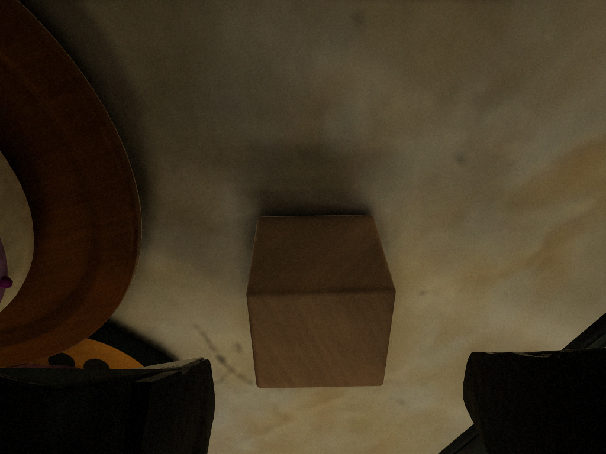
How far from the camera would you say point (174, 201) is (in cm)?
10.6

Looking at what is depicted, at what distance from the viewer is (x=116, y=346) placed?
12.7cm

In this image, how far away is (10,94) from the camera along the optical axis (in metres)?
0.082

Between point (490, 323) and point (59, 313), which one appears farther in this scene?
point (490, 323)

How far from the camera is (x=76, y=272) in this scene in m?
0.104

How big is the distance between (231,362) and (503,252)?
0.089m

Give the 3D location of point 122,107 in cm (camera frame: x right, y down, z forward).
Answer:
(-3.9, -2.6, 9.3)

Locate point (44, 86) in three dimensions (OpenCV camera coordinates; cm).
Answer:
(-4.7, -2.6, 7.8)

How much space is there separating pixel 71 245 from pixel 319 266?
5.9cm

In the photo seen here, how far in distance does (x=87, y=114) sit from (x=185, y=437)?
62 mm

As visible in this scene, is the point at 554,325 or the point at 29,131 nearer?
the point at 29,131

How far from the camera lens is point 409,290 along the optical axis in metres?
0.122

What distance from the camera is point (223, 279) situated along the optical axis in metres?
0.119

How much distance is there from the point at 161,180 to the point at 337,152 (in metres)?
0.043

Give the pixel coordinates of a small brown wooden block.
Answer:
(324, 319)

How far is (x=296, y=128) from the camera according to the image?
3.78 inches

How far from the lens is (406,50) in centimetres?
8.7

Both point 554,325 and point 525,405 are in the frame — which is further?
point 554,325
